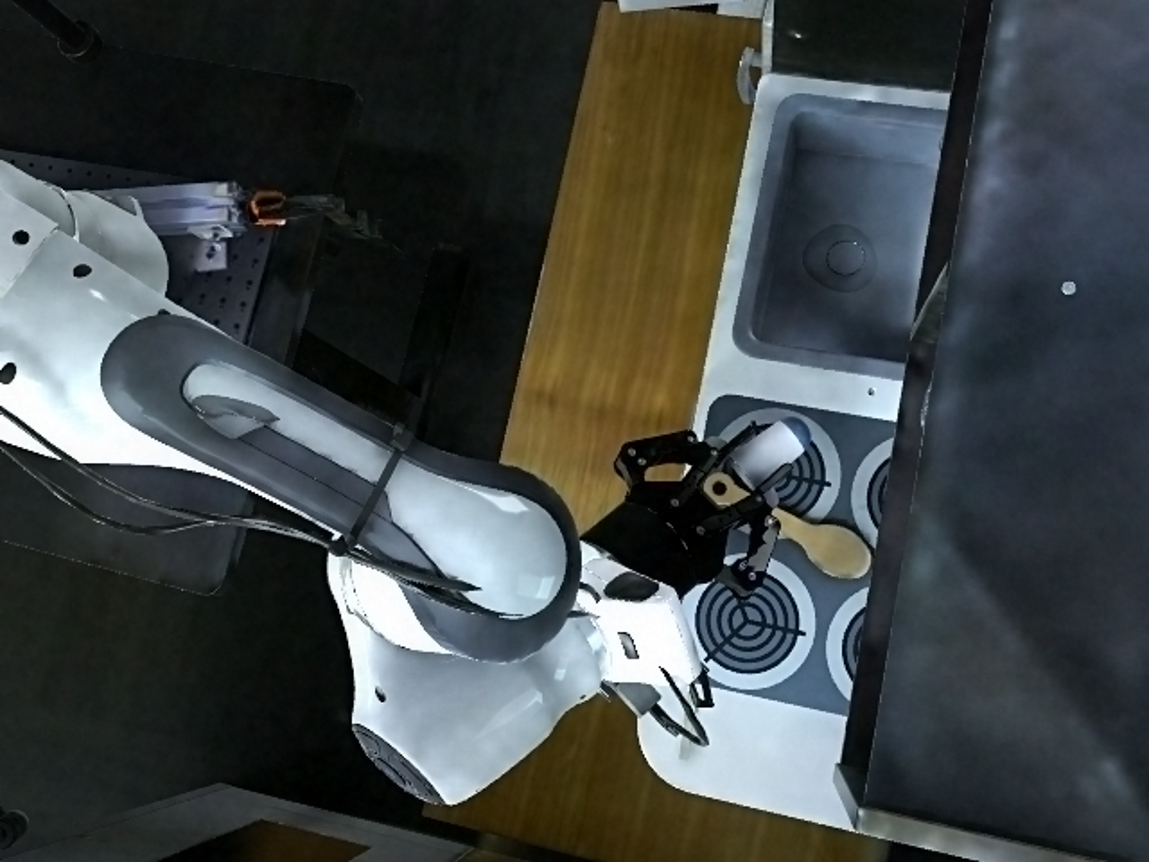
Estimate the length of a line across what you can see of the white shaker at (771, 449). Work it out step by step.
Actual size ~ 6.1 cm
Edge pixels: (738, 474), (806, 425)
Size in pixels = sqrt((806 - 738)**2 + (474 - 425)**2) = 84 px
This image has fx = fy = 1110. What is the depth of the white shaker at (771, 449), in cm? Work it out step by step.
Distance from the camera = focal length * actual size / size in pixels = 1110 * 6.1 / 84 = 80.6 cm
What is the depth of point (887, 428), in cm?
97.7
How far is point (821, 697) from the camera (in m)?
0.951
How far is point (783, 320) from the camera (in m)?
1.076
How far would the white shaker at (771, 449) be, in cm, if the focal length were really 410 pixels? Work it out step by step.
Distance from the camera = focal length * actual size / size in pixels = 410 * 6.1 / 84 = 29.8 cm
